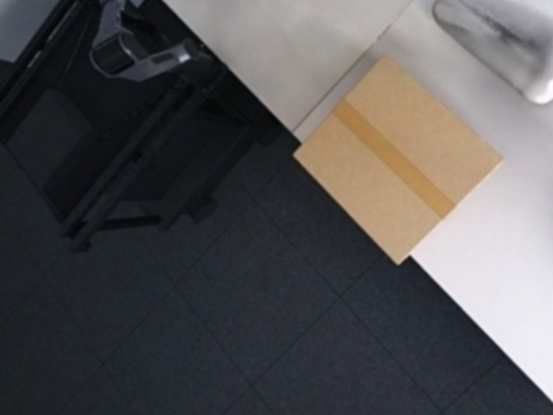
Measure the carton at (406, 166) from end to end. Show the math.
True size ≈ 35.9 cm
Edges: (341, 101), (452, 212)
Size in pixels = √((452 - 341)² + (212 - 101)²) = 157 px
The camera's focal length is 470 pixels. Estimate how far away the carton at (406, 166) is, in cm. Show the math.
Depth = focal length · true size / size in pixels = 470 · 35.9 / 157 = 107.5 cm
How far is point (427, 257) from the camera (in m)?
1.21
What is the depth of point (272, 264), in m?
2.15
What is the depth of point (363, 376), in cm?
197.9
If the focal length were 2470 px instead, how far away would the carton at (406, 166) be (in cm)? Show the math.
Depth = focal length · true size / size in pixels = 2470 · 35.9 / 157 = 564.8 cm
